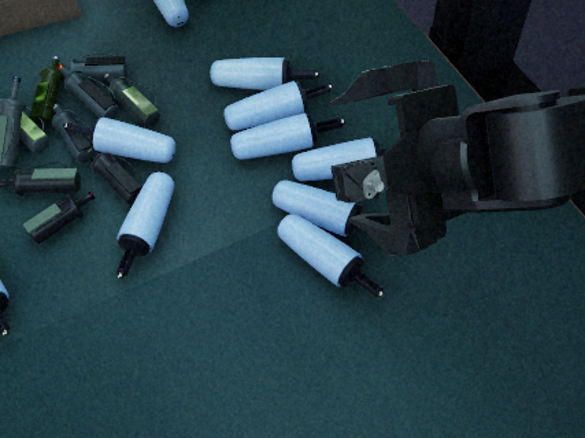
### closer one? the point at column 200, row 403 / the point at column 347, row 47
point at column 200, row 403

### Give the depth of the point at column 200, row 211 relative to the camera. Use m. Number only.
0.808

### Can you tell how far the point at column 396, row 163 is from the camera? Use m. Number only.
0.520

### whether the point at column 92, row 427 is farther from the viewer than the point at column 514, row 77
no

